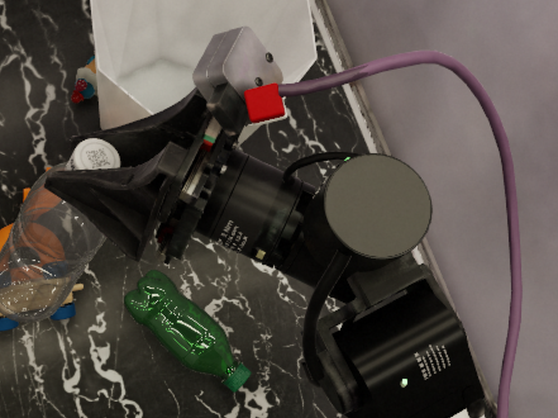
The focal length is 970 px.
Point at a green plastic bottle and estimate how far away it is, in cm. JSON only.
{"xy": [199, 341], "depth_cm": 105.6}
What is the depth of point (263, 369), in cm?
111.7
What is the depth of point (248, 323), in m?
1.130
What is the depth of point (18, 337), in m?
1.093
